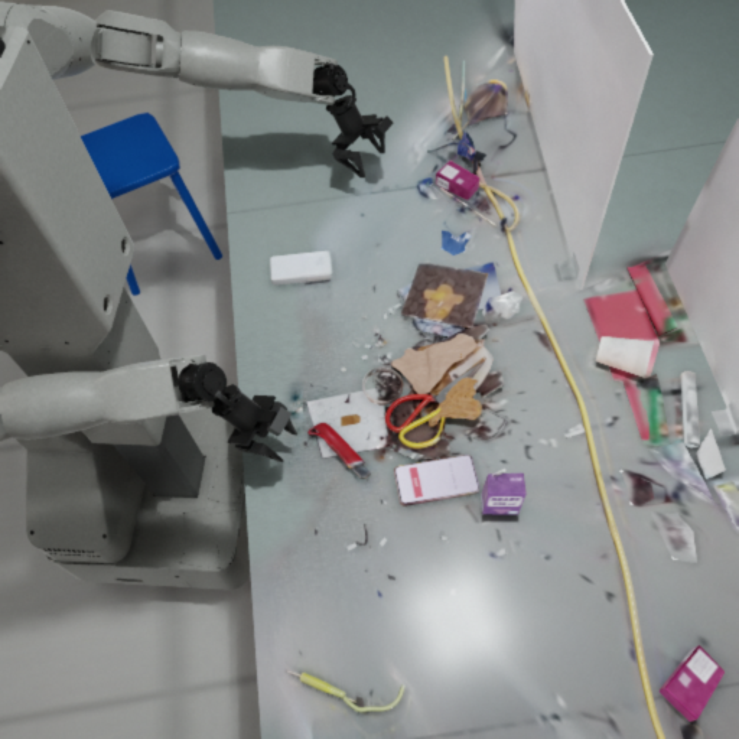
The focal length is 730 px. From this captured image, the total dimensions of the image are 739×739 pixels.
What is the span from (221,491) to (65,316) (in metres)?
0.886

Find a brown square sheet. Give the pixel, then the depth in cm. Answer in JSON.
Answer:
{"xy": [442, 299], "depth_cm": 157.3}

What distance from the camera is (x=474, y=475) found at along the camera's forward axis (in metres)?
1.381

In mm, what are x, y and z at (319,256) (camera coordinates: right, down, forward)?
(-113, -258, 1655)

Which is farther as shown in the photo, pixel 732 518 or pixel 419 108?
pixel 419 108

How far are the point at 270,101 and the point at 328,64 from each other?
43.6 cm

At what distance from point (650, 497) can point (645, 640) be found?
0.256 m

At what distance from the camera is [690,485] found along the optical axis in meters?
1.361

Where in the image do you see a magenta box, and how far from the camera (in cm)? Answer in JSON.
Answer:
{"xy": [462, 178], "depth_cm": 174.1}

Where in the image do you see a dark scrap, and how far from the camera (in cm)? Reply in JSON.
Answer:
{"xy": [635, 491], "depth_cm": 136.1}

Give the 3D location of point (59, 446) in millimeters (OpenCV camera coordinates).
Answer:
(-730, 182, 1714)

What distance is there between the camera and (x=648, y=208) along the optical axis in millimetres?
1712

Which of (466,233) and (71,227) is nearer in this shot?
(71,227)

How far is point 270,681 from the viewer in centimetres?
122.4

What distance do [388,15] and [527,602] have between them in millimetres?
1701

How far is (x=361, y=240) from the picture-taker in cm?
170.4

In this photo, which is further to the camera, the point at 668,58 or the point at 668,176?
the point at 668,58

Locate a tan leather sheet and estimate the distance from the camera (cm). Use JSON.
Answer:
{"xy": [435, 360], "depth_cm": 148.6}

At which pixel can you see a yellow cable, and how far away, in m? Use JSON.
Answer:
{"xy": [618, 550], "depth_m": 1.301}

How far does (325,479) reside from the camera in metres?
1.404

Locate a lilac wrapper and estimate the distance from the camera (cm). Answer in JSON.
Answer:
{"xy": [668, 453], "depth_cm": 139.0}

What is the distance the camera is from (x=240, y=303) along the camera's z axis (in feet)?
5.337

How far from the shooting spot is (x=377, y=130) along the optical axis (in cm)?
159.4
